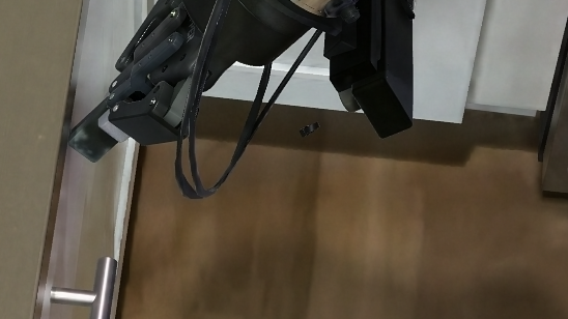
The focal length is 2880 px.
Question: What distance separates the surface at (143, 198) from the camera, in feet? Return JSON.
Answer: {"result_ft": 9}

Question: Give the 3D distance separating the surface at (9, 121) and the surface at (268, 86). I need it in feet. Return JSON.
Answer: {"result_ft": 3}

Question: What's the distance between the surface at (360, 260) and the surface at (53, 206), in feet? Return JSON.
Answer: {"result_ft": 3}

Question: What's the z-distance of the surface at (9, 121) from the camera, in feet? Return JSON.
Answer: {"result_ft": 5}

